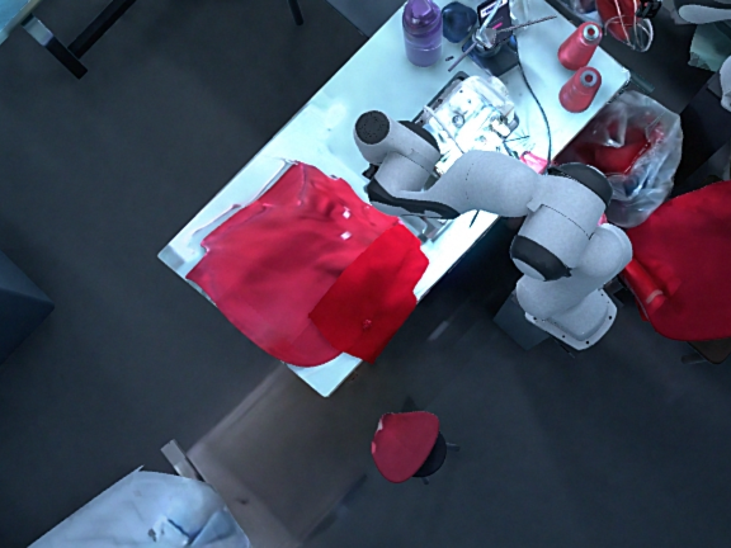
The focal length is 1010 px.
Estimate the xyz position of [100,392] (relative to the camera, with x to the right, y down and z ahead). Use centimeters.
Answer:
(-83.5, 37.4, 319.2)

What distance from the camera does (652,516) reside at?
303.8 centimetres

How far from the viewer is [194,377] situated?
318.0cm

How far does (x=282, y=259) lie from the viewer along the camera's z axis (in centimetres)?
242.8

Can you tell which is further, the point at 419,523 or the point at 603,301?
the point at 419,523

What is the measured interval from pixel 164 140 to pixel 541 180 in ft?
6.018

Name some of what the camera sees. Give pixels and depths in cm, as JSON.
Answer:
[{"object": "red stool cover", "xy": [406, 440], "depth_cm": 266.5}, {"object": "red thread cone", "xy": [574, 94], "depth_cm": 234.8}]

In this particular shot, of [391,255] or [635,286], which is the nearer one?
[391,255]

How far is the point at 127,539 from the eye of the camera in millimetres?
2897

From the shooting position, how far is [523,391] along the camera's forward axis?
311.1cm

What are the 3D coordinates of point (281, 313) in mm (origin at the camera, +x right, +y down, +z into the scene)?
(-201, 95, 2410)

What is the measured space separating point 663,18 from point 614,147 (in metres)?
0.895

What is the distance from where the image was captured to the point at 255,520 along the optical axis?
3.108 metres

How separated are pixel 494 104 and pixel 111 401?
1.618 meters

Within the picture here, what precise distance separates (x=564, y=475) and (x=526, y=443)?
0.481 ft

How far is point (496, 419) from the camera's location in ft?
10.187

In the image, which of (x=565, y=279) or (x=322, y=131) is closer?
(x=565, y=279)

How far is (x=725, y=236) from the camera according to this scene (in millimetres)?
2645
